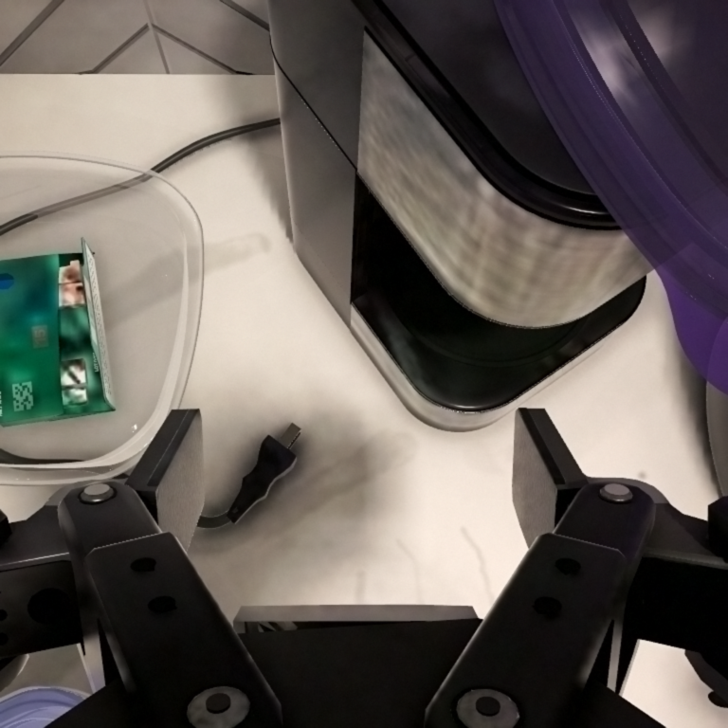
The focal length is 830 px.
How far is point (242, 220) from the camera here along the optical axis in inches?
18.75

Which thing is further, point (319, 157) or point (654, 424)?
point (654, 424)

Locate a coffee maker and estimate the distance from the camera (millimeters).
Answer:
(448, 289), 279 millimeters

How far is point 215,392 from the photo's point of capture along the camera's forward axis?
1.462ft

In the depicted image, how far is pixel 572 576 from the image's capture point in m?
0.10

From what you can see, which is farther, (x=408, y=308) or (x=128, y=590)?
(x=408, y=308)

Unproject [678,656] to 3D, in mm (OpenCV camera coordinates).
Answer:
(156, 146, 412)

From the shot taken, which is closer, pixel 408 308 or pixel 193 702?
pixel 193 702

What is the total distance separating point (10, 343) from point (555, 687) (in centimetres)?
40.7

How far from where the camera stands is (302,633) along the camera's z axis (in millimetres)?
101

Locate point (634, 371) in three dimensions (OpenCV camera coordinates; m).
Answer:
(0.149, 0.004, 0.455)

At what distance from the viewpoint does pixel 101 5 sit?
0.45 m

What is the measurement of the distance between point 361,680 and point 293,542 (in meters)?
0.34

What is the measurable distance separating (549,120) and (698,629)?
5.22 inches

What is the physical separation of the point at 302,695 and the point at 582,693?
3.1 centimetres

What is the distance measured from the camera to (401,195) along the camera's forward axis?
268 millimetres

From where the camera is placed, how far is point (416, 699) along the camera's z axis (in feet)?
0.29

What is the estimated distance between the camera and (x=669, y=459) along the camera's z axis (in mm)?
441
